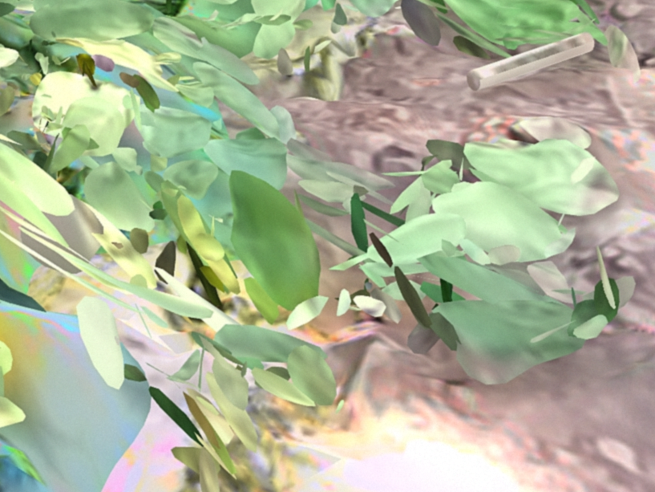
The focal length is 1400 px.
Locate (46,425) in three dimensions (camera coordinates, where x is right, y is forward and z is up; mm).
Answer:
(-122, 605, -78)

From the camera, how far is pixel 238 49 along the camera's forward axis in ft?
3.056

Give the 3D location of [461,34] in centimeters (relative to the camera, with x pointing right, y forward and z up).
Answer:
(9.3, 97.3, 14.6)

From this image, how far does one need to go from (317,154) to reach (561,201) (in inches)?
5.64

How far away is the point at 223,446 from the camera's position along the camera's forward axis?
598mm

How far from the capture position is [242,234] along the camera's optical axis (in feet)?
2.418

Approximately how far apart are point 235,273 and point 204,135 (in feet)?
0.285

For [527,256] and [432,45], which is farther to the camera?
[432,45]

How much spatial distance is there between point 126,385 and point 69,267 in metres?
0.096

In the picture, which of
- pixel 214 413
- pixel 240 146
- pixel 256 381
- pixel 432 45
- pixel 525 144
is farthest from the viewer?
pixel 432 45

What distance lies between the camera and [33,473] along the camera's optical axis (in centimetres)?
57.2

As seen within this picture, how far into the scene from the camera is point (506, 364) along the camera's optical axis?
2.226 feet

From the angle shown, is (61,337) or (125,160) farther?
(125,160)

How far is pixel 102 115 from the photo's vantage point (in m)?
0.772

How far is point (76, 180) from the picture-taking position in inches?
30.22

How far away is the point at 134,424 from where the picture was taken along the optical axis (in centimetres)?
64.5

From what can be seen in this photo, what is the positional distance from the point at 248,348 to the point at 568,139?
0.270 meters
